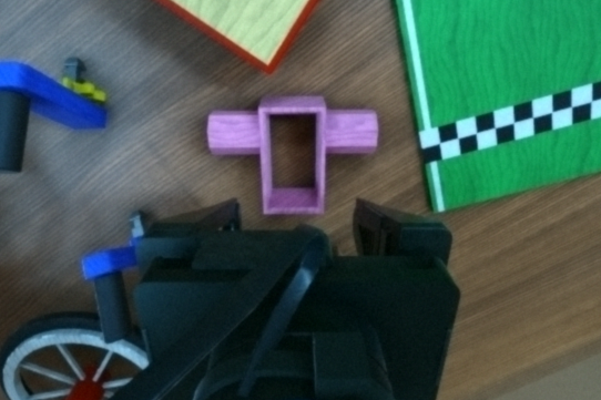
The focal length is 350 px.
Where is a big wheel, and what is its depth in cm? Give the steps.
Pixel: (93, 393)
Opposite edges: (35, 318), (102, 396)
Apparent size = sqrt((102 - 35)^2 + (396 - 318)^2) = 103 px
Real size ≈ 8.3 cm
Depth = focal length * real size / apparent size = 350 * 8.3 / 103 = 28.2 cm
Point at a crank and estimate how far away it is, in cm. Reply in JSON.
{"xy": [114, 299], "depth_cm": 20.5}
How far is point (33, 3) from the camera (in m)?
0.210
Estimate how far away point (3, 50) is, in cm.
22.0
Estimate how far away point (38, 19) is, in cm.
21.3
